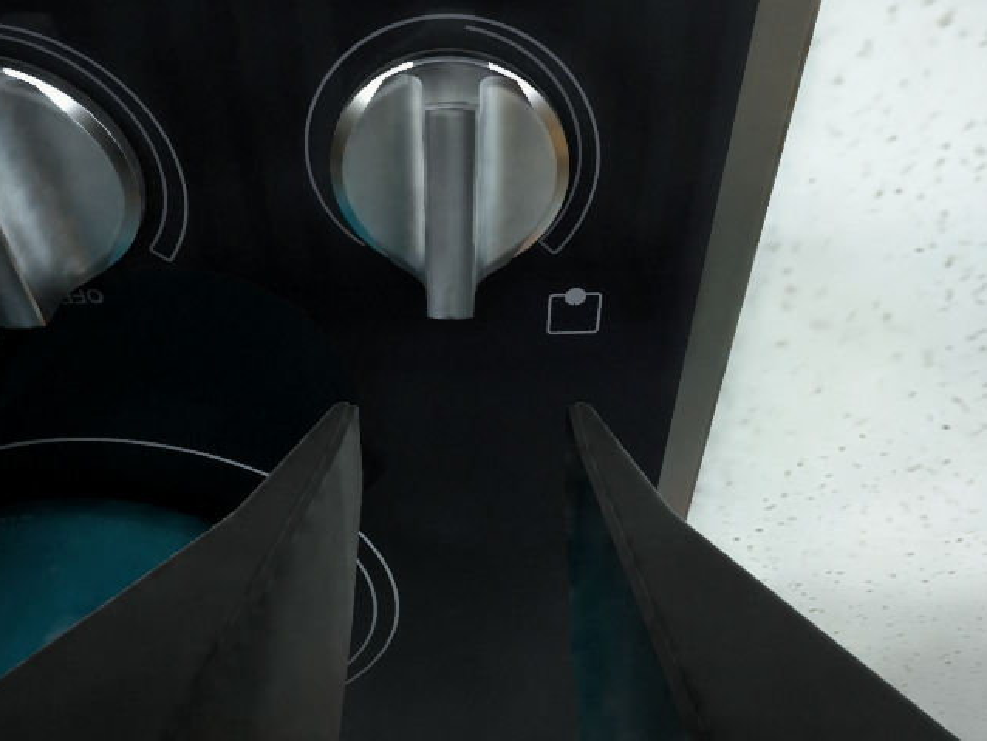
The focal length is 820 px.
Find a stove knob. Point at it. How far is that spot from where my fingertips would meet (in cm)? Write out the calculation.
Where the fingertips would meet: at (463, 446), depth: about 10.5 cm
Stove knob: at (440, 135), depth: about 12.1 cm
Forward = object depth - fingertip depth = 12.1 - 10.5 = 1.6 cm
Right of the fingertips: about -0.4 cm
Down from the fingertips: about -4.5 cm
Distance = sqrt(forward^2 + right^2 + down^2) = sqrt(1.6^2 + (-0.4)^2 + (-4.5)^2) = 4.8 cm
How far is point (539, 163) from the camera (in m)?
0.141
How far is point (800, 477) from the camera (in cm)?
21.7
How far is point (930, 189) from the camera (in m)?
0.160
